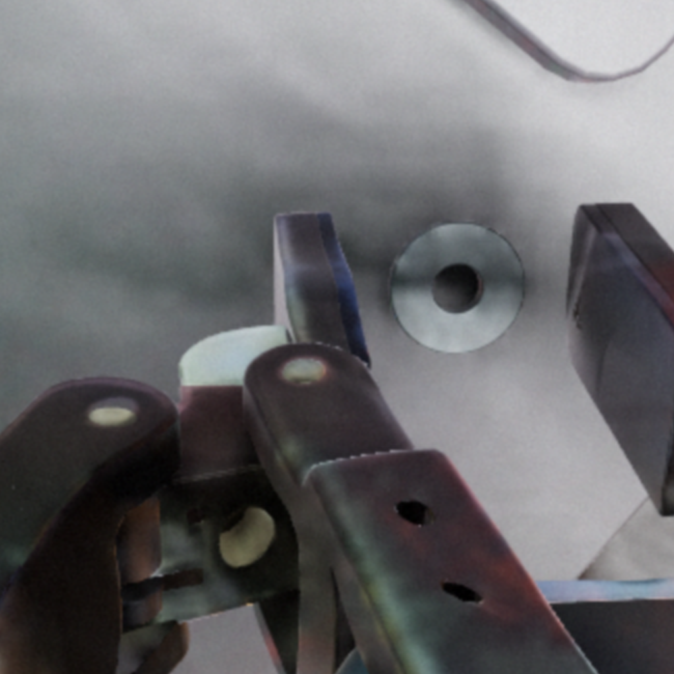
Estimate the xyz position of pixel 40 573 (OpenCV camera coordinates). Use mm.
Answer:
(-23, 18, 106)

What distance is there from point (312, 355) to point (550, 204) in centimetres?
7.4

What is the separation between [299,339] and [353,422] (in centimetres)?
2.3

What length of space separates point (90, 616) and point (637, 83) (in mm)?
116

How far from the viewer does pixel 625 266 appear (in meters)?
0.16

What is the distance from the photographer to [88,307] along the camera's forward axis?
0.19 meters

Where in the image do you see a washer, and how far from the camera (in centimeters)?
(500, 268), 19.4 centimeters

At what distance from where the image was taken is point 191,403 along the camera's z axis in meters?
0.14

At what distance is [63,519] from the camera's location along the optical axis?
0.361 ft

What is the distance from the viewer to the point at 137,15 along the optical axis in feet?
0.59

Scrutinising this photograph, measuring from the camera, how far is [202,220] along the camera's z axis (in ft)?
0.62

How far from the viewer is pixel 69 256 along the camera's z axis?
18.9cm

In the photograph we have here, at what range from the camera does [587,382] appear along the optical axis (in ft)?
0.57

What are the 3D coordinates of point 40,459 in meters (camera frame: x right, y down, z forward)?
(-0.025, 0.010, 0.116)
